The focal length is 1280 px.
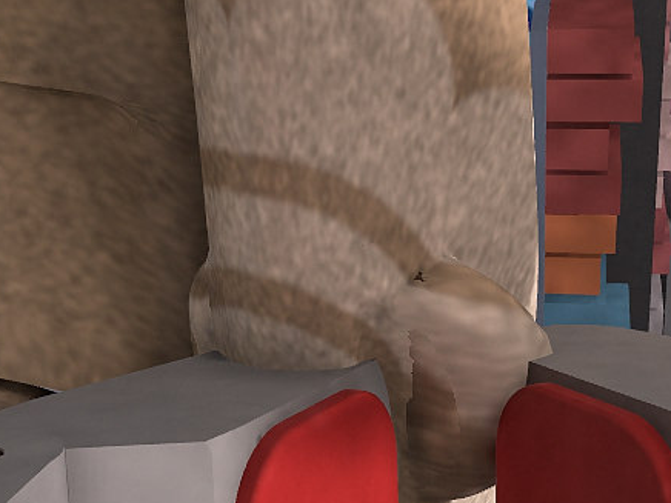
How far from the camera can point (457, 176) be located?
0.463 ft

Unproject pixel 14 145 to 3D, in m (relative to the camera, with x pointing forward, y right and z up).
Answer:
(0.161, -0.040, 0.013)

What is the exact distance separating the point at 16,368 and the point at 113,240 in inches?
1.04

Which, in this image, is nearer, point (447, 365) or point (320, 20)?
point (320, 20)

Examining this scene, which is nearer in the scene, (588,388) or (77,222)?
(588,388)

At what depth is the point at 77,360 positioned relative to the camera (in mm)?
168

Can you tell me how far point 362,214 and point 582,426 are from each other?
3.1cm

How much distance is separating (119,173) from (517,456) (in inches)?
2.31

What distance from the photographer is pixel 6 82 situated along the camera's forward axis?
15.9 centimetres

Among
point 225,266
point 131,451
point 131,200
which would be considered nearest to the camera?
point 131,451

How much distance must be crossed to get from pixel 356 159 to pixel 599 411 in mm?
35

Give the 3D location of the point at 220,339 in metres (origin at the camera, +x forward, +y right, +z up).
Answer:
(0.148, -0.013, -0.010)

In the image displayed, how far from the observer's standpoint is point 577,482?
130 mm

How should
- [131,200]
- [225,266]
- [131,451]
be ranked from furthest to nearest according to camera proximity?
[131,200]
[225,266]
[131,451]

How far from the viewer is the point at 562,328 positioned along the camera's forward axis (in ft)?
0.51

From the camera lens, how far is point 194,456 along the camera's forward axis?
0.381 ft

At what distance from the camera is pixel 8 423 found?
0.409 feet

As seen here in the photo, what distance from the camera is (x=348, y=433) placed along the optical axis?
0.13m

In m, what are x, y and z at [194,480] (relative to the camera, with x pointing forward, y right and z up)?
(0.117, -0.013, -0.021)

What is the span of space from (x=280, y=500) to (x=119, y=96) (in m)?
0.06

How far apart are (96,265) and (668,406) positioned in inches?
2.97

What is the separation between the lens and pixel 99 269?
0.532ft

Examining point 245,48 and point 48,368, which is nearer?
point 245,48
